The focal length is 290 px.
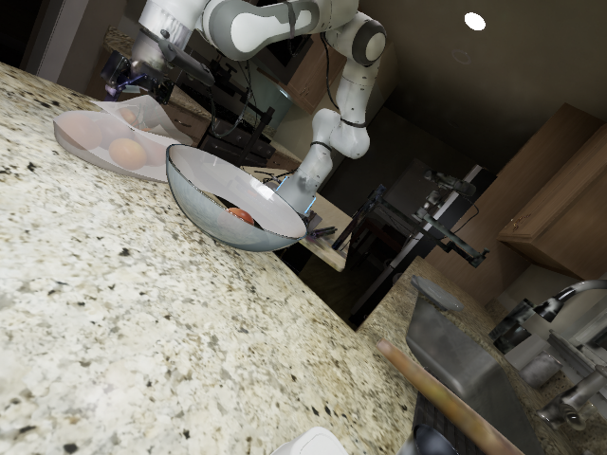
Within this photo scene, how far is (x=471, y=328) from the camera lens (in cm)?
128.5

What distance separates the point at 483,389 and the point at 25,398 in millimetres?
1408

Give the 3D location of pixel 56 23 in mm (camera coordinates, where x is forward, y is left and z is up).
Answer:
(1552, 1335, 1104)

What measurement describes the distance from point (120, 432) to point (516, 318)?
5.187 ft

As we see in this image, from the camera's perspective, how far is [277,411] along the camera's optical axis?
1.007 ft

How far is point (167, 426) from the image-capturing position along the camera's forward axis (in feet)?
0.763

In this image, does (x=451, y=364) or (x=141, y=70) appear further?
(x=451, y=364)

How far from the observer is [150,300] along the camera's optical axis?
0.328 meters

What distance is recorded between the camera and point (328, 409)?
35.5 centimetres

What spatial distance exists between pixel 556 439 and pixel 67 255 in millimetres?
1152

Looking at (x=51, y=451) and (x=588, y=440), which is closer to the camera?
(x=51, y=451)

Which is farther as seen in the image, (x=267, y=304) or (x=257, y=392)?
(x=267, y=304)

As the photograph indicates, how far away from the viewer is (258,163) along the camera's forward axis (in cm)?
246.2

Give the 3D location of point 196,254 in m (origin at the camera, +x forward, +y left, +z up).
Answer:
(0.460, 0.171, -0.043)

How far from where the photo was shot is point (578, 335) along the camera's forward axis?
1.210 meters

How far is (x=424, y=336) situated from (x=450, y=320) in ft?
0.443

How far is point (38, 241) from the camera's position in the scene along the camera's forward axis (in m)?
0.303
